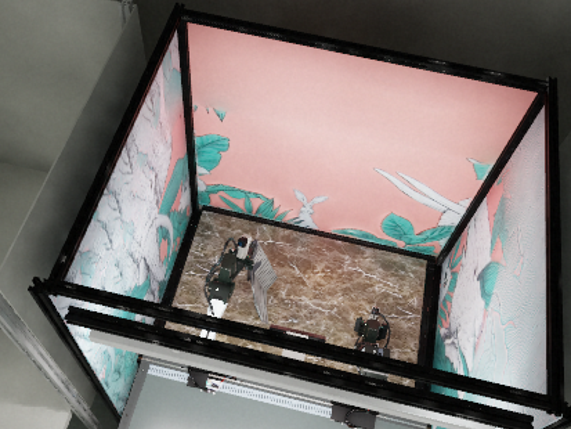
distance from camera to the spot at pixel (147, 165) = 6.9ft
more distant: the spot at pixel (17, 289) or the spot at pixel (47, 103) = The spot at pixel (47, 103)
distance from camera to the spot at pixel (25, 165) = 10.1ft
